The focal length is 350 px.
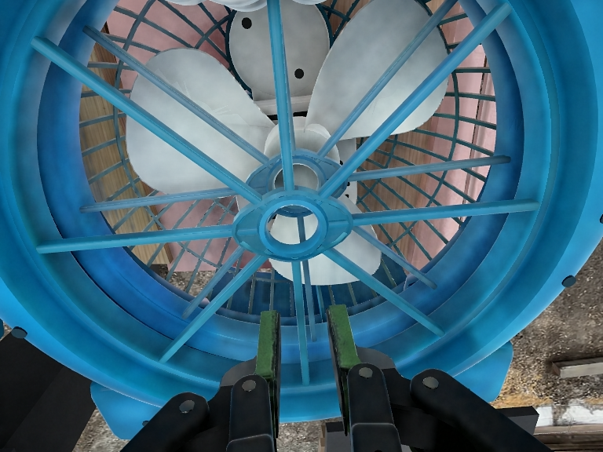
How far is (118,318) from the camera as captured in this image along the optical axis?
0.573 feet

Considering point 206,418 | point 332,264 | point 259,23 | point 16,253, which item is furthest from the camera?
point 332,264

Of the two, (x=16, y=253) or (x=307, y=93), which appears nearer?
(x=16, y=253)

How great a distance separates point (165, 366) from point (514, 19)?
0.207m

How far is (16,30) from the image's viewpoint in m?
0.103

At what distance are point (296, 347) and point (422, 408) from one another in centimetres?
12.4

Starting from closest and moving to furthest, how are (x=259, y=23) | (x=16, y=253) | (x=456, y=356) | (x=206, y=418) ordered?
(x=206, y=418) → (x=16, y=253) → (x=456, y=356) → (x=259, y=23)

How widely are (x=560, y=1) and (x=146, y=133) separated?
18.1cm

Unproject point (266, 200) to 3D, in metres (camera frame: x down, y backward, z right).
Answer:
(-0.010, -0.137, -0.014)

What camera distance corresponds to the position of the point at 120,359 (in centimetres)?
17.0

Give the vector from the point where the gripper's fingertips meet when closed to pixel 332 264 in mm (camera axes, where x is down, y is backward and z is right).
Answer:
(-21, -83, 20)

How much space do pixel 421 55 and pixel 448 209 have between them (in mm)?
92

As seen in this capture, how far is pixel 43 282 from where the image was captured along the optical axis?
0.486ft

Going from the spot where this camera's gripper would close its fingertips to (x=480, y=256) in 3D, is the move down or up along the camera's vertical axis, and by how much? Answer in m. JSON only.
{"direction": "up", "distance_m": 0.030}

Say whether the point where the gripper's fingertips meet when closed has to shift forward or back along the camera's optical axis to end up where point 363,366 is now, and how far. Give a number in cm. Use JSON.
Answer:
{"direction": "back", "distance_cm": 4.1}

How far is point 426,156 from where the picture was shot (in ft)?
1.011

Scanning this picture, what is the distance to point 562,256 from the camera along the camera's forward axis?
0.476 feet

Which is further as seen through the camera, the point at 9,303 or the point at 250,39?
the point at 250,39

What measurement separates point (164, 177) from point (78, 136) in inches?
1.70

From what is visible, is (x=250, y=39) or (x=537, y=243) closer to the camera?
(x=537, y=243)

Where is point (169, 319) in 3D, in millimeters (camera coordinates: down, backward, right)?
(53, -200, -75)

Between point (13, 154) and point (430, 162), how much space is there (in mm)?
279

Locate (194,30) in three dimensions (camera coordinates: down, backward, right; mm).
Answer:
(-141, -255, -78)

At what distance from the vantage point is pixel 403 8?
16.5 cm

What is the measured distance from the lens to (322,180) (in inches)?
6.62

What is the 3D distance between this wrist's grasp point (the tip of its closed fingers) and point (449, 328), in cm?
8.0

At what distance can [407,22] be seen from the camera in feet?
0.562
